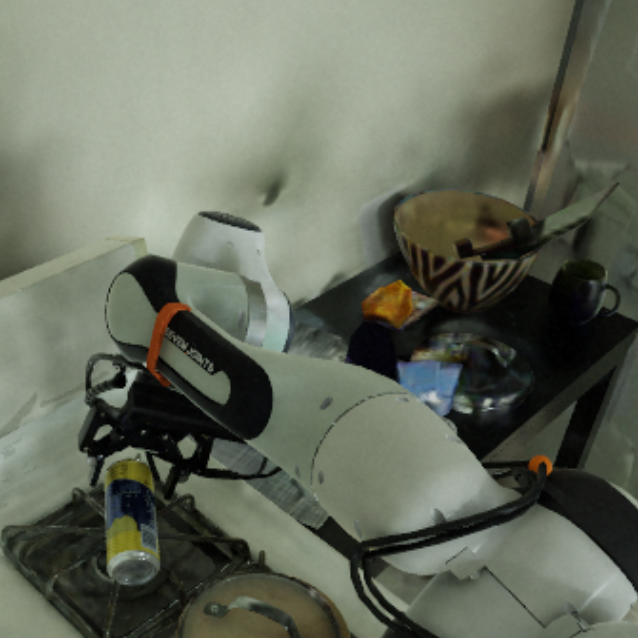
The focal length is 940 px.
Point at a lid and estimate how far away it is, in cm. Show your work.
Position in the image: (258, 619)
Endpoints: (179, 637), (340, 637)
Size in pixels = 340 - 179 = 161 px
True size: about 16.5 cm
Distance from the camera = focal length * true size / size in pixels = 940 * 16.5 / 161 = 96.3 cm
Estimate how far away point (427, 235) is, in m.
1.888
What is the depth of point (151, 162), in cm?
138.1
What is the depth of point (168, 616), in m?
1.038
